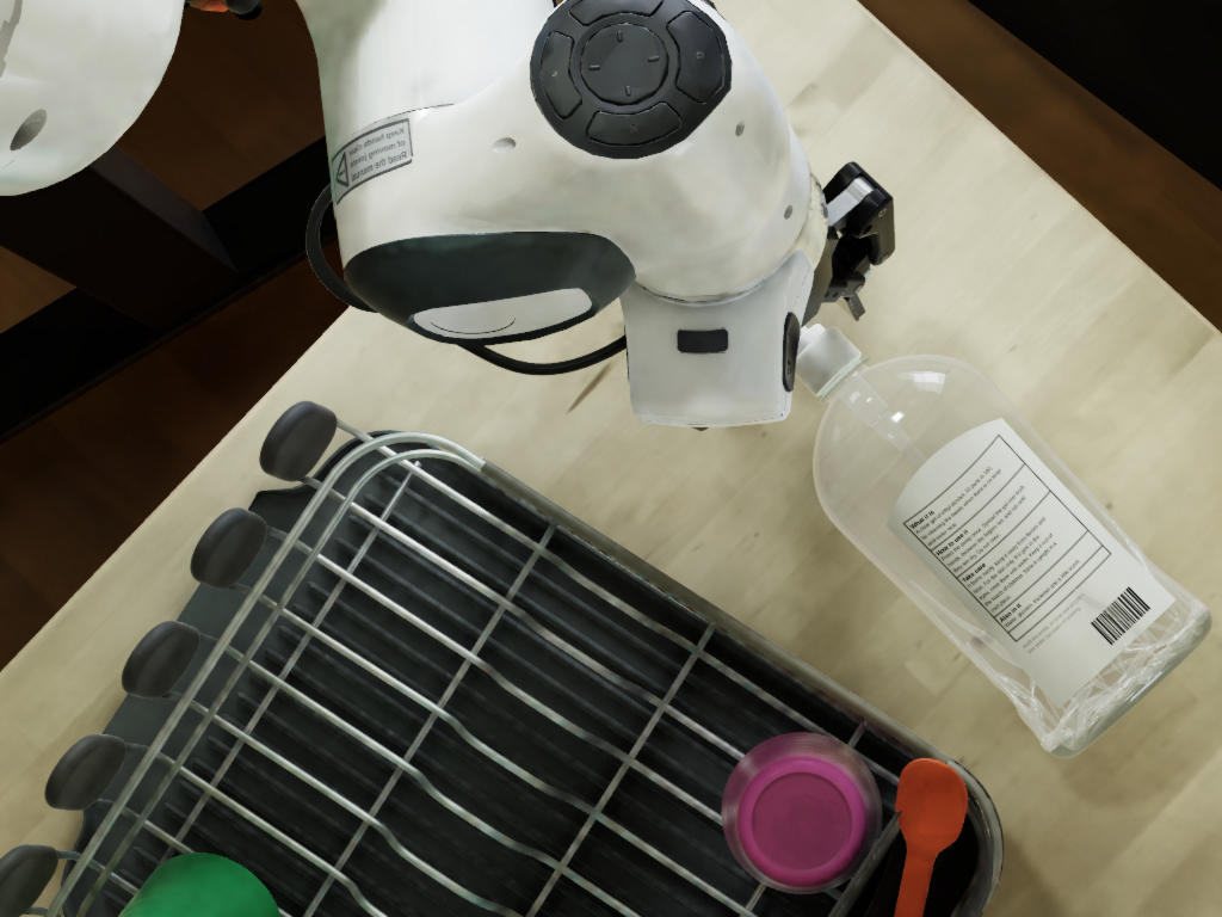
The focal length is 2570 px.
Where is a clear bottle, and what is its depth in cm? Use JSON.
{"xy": [932, 500], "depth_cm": 120.7}
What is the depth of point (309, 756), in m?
1.265
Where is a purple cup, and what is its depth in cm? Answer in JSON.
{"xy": [810, 823], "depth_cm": 113.1}
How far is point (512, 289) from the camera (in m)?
0.956
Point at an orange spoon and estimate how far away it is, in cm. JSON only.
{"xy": [924, 793], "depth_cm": 110.4}
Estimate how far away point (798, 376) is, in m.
1.248
